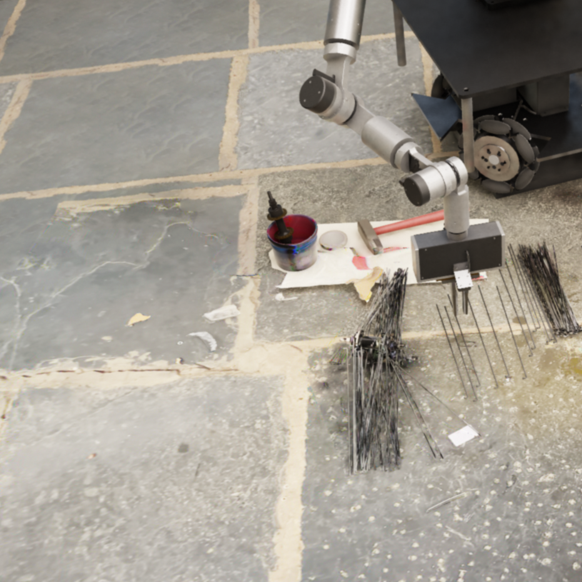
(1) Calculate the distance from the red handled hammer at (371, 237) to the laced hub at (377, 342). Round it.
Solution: 0.4 m.
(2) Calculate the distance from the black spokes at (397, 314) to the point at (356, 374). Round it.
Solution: 0.2 m.
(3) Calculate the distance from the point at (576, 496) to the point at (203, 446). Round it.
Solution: 0.6 m.
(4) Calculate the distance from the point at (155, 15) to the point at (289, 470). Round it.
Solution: 1.8 m.
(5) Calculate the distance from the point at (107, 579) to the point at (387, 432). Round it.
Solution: 0.5 m.
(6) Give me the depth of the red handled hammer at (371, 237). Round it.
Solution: 2.4 m.
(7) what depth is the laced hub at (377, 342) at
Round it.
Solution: 2.1 m.
